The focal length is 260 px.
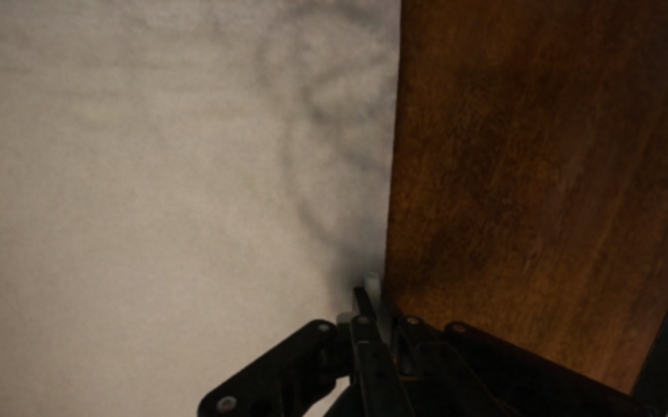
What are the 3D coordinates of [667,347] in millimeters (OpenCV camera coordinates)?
(1351, 564, 1087)

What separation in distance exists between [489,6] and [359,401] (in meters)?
0.202

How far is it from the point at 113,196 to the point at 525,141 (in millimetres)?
243

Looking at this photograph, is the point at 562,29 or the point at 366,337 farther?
the point at 562,29

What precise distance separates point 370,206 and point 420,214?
0.032 meters

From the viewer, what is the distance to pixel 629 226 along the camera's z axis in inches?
6.66

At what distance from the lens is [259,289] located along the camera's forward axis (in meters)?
0.160

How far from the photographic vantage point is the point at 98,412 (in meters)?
0.166

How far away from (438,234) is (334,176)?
7.4 centimetres

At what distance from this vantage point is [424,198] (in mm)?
161

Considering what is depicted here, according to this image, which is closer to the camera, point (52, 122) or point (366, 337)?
point (366, 337)

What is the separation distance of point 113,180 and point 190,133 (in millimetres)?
52

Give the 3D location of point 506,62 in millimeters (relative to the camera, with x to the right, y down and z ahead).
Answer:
(99, -84, 154)

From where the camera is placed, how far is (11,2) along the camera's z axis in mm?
137

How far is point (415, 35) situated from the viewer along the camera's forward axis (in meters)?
0.150

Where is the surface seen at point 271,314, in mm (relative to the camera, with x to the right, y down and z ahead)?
(-38, 66, 162)

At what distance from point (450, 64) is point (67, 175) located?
8.93 inches

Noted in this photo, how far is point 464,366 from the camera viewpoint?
0.278 ft

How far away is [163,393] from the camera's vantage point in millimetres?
166

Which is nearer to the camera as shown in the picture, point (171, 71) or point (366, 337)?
point (366, 337)

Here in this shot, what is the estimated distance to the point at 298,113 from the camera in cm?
15.0
